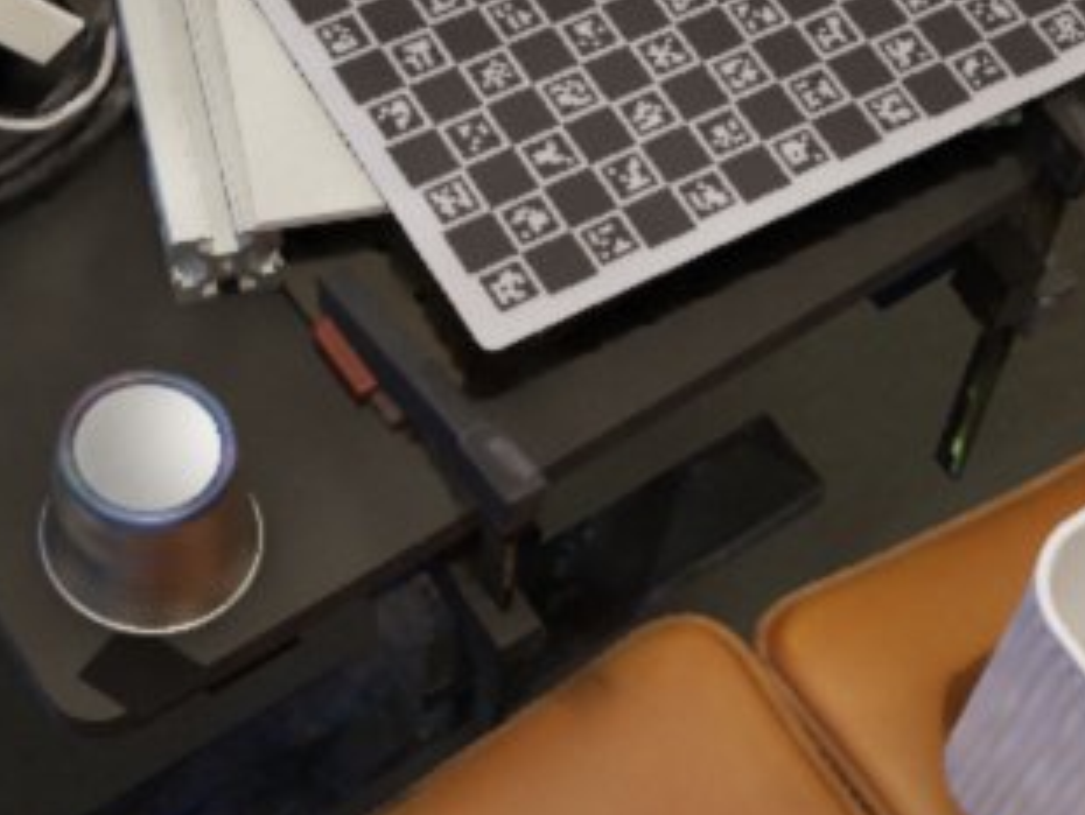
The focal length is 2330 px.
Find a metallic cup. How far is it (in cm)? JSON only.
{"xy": [162, 463], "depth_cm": 72.9}
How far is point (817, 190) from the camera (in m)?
0.824
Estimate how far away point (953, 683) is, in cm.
83.1
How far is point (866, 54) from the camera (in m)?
0.858
